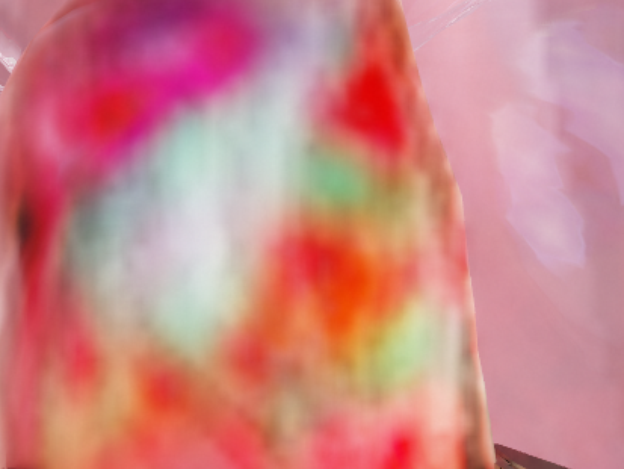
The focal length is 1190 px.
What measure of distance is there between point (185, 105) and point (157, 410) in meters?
0.03

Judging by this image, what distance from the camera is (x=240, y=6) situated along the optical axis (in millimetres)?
115

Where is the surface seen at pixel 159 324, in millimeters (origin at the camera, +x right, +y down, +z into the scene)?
(-13, 7, 98)

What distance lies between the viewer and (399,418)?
0.10 metres

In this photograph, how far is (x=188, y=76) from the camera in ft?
0.36

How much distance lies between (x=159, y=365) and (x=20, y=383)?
14mm

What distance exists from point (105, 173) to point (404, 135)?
0.03 m

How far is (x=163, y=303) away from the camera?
9.9 cm

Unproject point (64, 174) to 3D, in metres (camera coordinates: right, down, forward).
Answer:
(-0.023, -0.006, 0.111)

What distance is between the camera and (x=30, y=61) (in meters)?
0.12

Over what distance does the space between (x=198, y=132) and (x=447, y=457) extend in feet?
0.12

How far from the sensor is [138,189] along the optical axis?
10.5 centimetres

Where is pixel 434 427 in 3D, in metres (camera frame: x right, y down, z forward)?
(0.011, 0.017, 0.104)

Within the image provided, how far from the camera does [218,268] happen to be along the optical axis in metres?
0.10

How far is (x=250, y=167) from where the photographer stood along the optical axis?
105mm

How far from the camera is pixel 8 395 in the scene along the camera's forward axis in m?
0.10

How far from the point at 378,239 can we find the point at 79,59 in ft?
0.11
